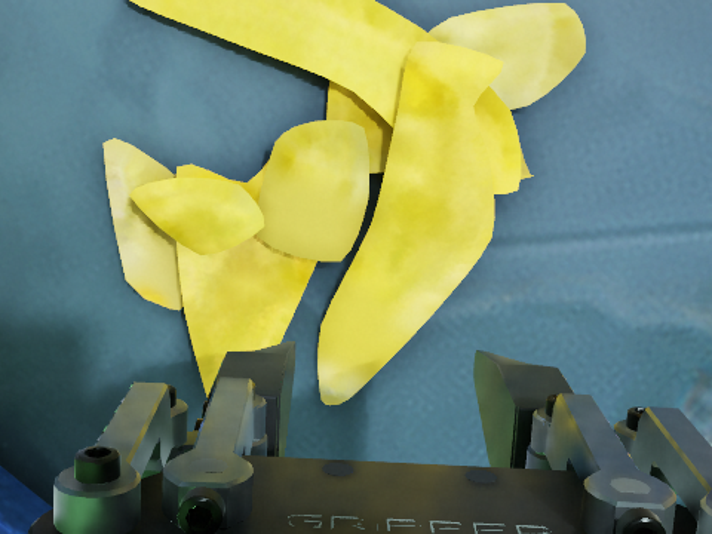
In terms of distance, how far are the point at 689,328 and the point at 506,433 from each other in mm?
141

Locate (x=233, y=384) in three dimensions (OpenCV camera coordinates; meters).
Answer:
(-0.019, 0.018, 0.154)

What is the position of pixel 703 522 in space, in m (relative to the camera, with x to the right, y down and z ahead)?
(0.041, 0.030, 0.119)

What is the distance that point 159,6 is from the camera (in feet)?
0.918

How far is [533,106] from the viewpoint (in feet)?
0.952

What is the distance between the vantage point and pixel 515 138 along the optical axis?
0.279 meters

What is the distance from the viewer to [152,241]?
0.295 meters

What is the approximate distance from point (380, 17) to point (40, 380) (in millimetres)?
150

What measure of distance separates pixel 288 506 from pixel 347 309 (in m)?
0.167

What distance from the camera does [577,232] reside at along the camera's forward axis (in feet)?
0.976

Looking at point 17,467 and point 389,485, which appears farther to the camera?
point 17,467

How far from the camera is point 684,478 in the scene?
0.439 feet

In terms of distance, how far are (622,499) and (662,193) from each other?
191 millimetres

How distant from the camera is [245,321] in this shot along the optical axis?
0.297 metres

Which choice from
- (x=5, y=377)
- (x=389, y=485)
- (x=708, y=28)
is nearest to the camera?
(x=389, y=485)

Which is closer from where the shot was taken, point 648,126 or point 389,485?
point 389,485

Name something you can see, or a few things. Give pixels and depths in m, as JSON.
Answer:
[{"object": "yellow curved strip", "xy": [426, 211], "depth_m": 0.281}]

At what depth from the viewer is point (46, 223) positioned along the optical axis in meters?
0.297
